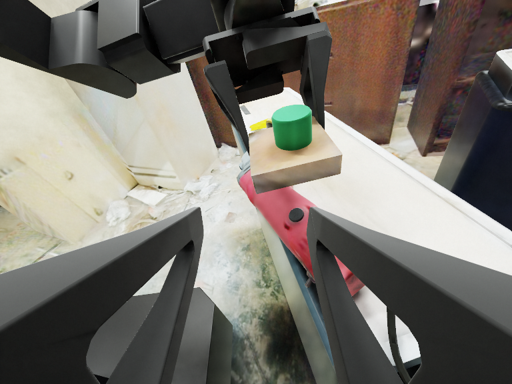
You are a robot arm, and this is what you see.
[request] how far are the fingertips from the wooden block at (321, 152)? I need it in inches. Answer in JSON.
[reply] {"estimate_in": 3.6}
[request] Is the green cylinder at (291, 130) to the gripper's left or to its right? Answer in JSON.
[reply] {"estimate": "right"}
[request] Is the gripper pointing at the point at (269, 95) tightly enough, meaning within 1 inch? Answer in JSON.
[reply] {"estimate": false}
[request] Would lining up on the point at (456, 203) mean heading right? Answer in JSON.
[reply] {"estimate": true}
[request] The green cylinder at (291, 130) - up or down from the gripper axis in the wrist image? Answer in JSON.
[reply] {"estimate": "up"}
[request] What is the forward (approach-axis) distance from the jaw tips to the green cylinder at (291, 130)? I need it in inches. Answer in JSON.
[reply] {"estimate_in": 3.1}
[request] To get my fingers lined up with the point at (325, 173), which way and how far do I move sideways? I need it in inches. Answer in JSON. Use signs: + is right.
[reply] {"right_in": 2.0}
